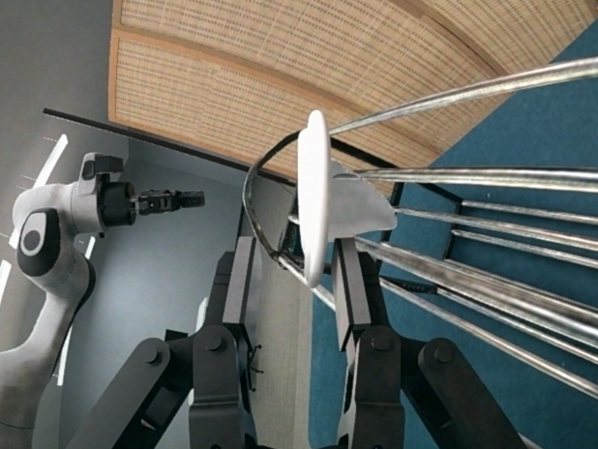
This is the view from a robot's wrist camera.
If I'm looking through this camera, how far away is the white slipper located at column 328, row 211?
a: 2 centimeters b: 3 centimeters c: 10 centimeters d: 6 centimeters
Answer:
c: 10 centimeters
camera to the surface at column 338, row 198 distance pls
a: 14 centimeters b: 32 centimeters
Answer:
b: 32 centimeters
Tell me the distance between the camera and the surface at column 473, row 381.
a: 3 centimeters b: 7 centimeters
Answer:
b: 7 centimeters
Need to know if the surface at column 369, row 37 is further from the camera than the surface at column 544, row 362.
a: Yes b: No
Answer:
a: Yes
